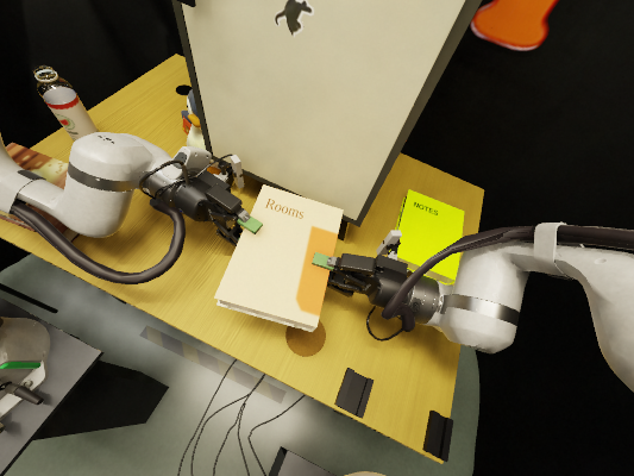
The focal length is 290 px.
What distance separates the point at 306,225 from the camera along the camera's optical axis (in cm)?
54.4

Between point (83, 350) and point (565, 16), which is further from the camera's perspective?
point (565, 16)

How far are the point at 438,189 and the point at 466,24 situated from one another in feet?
2.190

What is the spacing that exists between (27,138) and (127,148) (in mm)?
1038

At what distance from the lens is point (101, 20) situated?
104.1 centimetres

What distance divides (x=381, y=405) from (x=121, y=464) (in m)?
1.061

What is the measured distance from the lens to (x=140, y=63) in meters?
1.220

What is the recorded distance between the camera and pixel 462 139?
0.915 meters

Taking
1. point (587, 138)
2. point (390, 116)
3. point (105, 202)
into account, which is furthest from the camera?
point (587, 138)

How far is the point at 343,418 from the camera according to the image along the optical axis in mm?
1225

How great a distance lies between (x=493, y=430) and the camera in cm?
117.9

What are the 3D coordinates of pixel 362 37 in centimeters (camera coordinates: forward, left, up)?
(35.8, -5.7, 24.9)

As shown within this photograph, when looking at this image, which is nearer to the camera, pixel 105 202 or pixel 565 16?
pixel 105 202

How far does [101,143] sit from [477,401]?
168.0 cm

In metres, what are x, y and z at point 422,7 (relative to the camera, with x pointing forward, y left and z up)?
(0.311, -0.115, 0.250)

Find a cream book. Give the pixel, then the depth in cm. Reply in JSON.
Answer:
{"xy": [281, 294], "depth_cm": 47.0}

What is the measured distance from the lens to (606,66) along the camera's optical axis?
2.122 feet

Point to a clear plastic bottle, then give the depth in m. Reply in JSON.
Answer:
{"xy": [68, 102], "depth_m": 0.683}

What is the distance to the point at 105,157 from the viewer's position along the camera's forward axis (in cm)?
45.6
